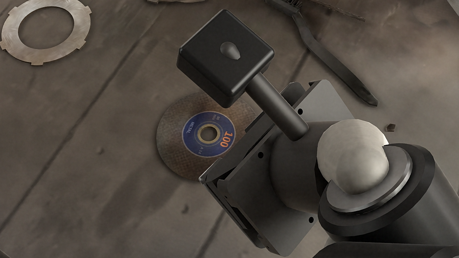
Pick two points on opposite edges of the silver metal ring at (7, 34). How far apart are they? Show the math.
Actual span: about 9.6 cm
Opposite edges: (1, 33), (89, 33)
Span in the image = 89 - 1 = 88 px
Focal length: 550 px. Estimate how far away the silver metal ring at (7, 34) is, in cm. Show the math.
Depth = focal length * actual span / span in the image = 550 * 9.6 / 88 = 60.0 cm
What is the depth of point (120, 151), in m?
0.519
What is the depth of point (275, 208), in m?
0.337
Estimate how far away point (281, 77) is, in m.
0.554
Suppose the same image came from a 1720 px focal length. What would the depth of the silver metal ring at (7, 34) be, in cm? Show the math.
Depth = focal length * actual span / span in the image = 1720 * 9.6 / 88 = 187.6 cm
